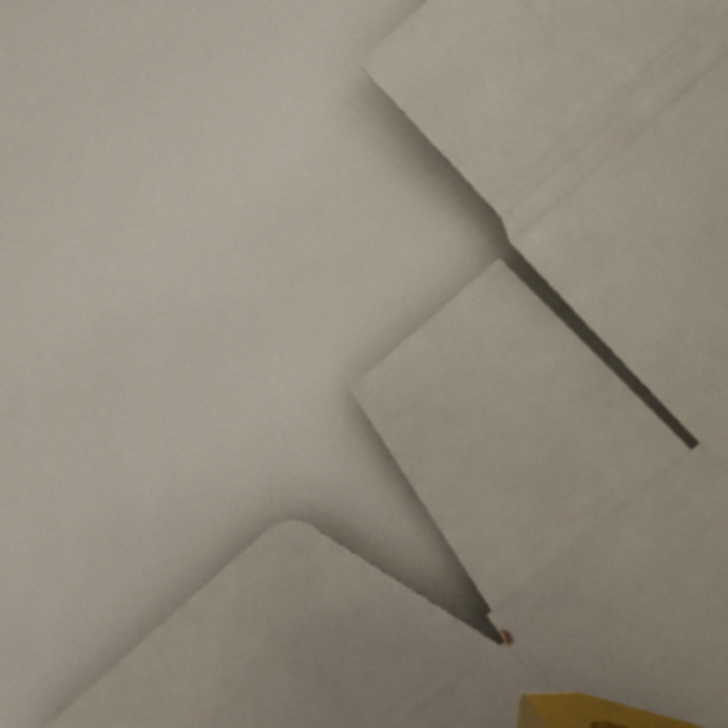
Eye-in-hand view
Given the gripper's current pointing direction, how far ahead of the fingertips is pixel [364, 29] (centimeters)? 14.2 centimetres
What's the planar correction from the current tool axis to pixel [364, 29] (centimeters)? right by 1.9 centimetres; up by 4.7 centimetres
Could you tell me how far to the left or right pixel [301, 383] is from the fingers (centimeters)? right by 0.4 centimetres
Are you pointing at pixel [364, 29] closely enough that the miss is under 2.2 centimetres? no
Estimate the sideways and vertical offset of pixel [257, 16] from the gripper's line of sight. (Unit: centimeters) left by 0.2 centimetres; up by 4.7 centimetres
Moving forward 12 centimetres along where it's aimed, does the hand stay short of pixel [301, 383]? no
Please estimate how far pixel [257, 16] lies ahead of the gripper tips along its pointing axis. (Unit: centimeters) 16.0 centimetres
